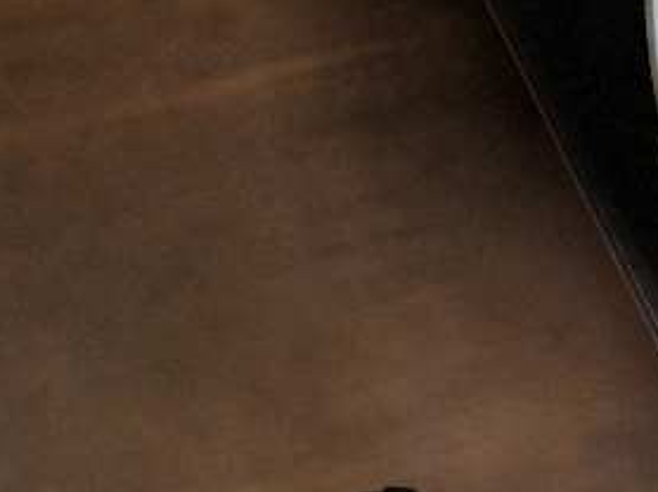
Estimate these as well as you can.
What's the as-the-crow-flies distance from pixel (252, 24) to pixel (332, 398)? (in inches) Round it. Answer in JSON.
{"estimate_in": 3}
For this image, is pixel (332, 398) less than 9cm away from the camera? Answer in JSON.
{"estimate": false}
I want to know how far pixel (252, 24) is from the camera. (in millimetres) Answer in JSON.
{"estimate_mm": 190}
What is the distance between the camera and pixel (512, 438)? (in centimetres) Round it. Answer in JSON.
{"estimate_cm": 19}
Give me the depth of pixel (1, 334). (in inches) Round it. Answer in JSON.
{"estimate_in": 7}
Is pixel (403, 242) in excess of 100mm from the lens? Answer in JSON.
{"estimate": true}
